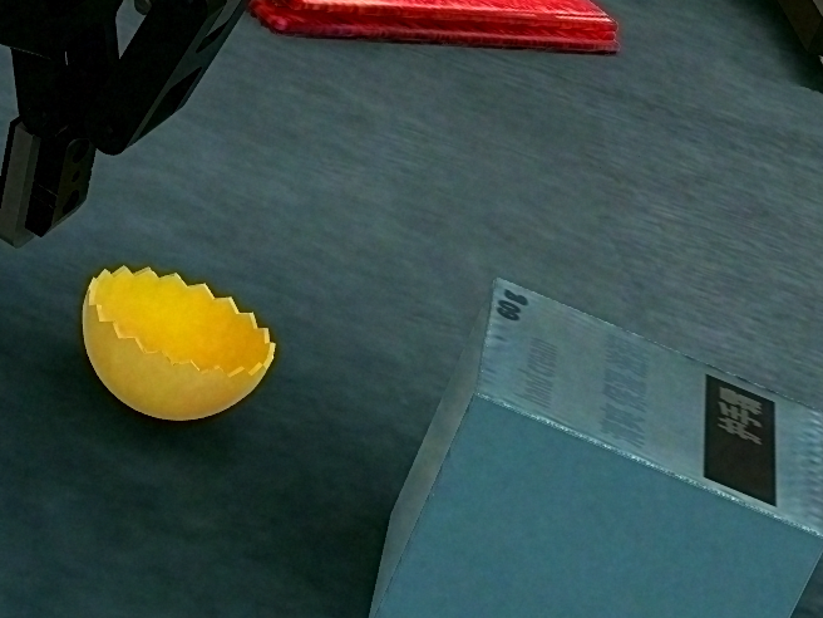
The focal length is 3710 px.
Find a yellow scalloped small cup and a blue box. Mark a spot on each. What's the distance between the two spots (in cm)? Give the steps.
Yellow scalloped small cup: pixel (177, 377), depth ~ 87.5 cm
Blue box: pixel (601, 557), depth ~ 82.8 cm
Offset in the image plane ~ 10.9 cm
Depth offset = 87.5 - 82.8 = 4.7 cm
Straight-line distance = sqrt(offset in the image plane**2 + depth offset**2) = sqrt(10.9**2 + 4.7**2) = 11.9 cm
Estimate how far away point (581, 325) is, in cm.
87.1
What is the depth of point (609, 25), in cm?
127.5
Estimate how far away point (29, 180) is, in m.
0.877
